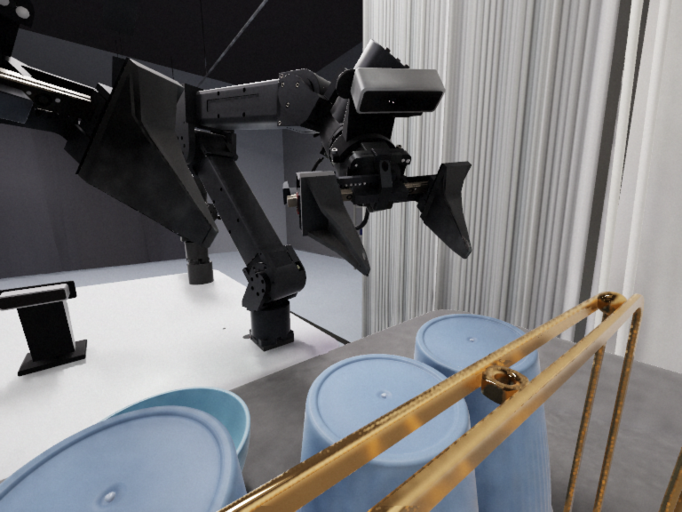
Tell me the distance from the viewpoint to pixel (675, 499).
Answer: 3.7 inches
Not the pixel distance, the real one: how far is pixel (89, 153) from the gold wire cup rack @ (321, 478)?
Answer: 6.5 inches
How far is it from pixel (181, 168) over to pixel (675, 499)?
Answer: 8.6 inches
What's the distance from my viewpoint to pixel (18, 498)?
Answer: 2.6 inches
